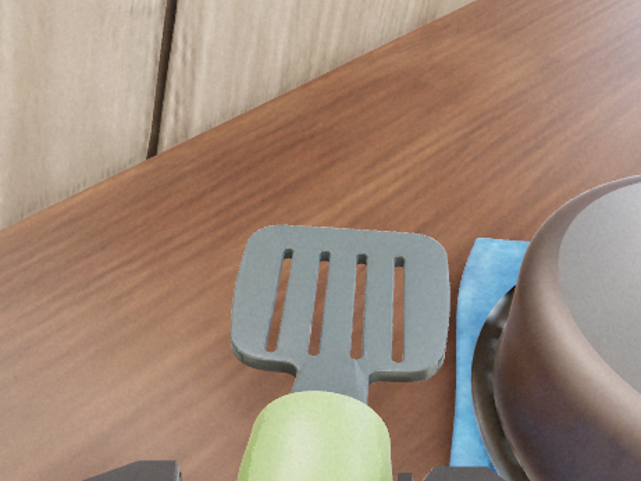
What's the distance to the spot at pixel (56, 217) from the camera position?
23.0 cm
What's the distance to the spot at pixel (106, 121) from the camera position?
23.5 cm
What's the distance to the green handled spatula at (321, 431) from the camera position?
10.6 cm
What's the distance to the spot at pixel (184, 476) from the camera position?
17.1 cm
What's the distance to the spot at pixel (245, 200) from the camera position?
23.8 cm
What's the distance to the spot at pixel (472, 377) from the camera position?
18.0 cm
